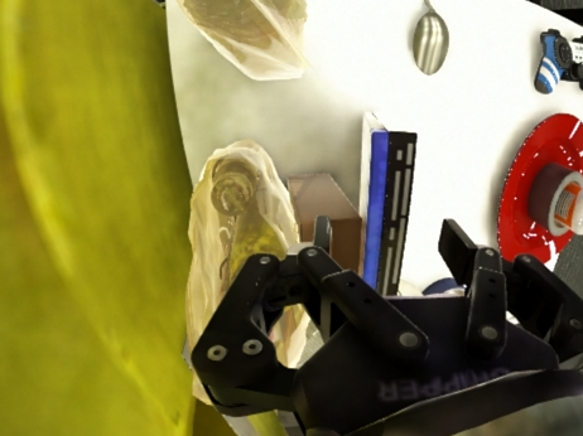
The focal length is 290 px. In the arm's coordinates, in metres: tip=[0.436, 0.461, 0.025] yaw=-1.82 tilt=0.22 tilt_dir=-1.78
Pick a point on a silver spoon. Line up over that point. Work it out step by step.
Silver spoon: at (430, 51)
Where the gripper would land: (375, 216)
Gap right in the picture ≈ 0.095 m
Gap up in the picture ≈ 0.126 m
Picture right, in the arm's axes = (cos(yaw), sin(yaw)) = (cos(-1.82), sin(-1.82)) = (-0.247, -0.969)
Picture up, in the arm's axes = (-sin(yaw), cos(yaw)) = (0.969, -0.247)
Move = gap right · picture right + gap up · picture up = 0.095 · (-0.247, -0.969) + 0.126 · (0.969, -0.247) = (0.099, -0.123) m
Target = tip + move = (0.436, 0.461) + (0.099, -0.123) = (0.535, 0.338) m
Distance to move = √(0.099² + (-0.123)²) = 0.158 m
Lined up before moving (within 0.02 m)? 0.158 ≥ 0.02, so no
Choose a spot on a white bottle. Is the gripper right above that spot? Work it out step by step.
White bottle: at (576, 206)
Where the gripper would land: (375, 216)
Gap right in the picture ≈ 0.320 m
Gap up in the picture ≈ -0.025 m (as if seen from straight overhead; perspective puts the point's pixel above the landing spot)
Picture right, in the arm's axes = (cos(yaw), sin(yaw)) = (cos(-1.82), sin(-1.82)) = (-0.247, -0.969)
Picture up, in the arm's axes = (-sin(yaw), cos(yaw)) = (0.969, -0.247)
Move = gap right · picture right + gap up · picture up = 0.320 · (-0.247, -0.969) + (-0.025) · (0.969, -0.247) = (-0.103, -0.304) m
Target = tip + move = (0.436, 0.461) + (-0.103, -0.304) = (0.333, 0.157) m
Distance to move = √((-0.103)² + (-0.304)²) = 0.321 m
Lined up (within 0.02 m)? 0.321 ≥ 0.02, so no
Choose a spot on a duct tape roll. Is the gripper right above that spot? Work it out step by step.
Duct tape roll: at (547, 184)
Where the gripper would land: (375, 216)
Gap right in the picture ≈ 0.303 m
Gap up in the picture ≈ -0.012 m (as if seen from straight overhead; perspective puts the point's pixel above the landing spot)
Picture right, in the arm's axes = (cos(yaw), sin(yaw)) = (cos(-1.82), sin(-1.82)) = (-0.247, -0.969)
Picture up, in the arm's axes = (-sin(yaw), cos(yaw)) = (0.969, -0.247)
Move = gap right · picture right + gap up · picture up = 0.303 · (-0.247, -0.969) + (-0.012) · (0.969, -0.247) = (-0.086, -0.291) m
Target = tip + move = (0.436, 0.461) + (-0.086, -0.291) = (0.350, 0.170) m
Distance to move = √((-0.086)² + (-0.291)²) = 0.303 m
Lined up (within 0.02 m)? 0.303 ≥ 0.02, so no
